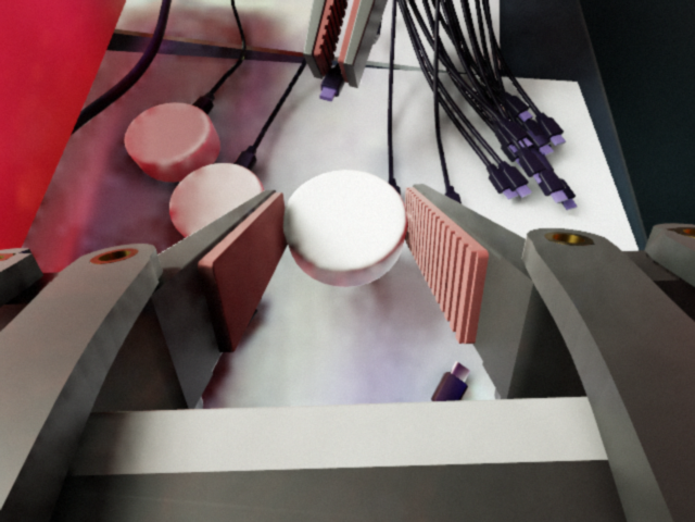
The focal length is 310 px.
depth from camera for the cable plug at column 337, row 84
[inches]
It's 5.9 inches away.

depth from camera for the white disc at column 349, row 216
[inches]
It's 4.6 inches away.

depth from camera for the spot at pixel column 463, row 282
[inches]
It's 2.4 inches away.

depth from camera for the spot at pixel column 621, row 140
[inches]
It's 45.4 inches away.

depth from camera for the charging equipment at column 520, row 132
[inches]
It's 7.3 inches away.

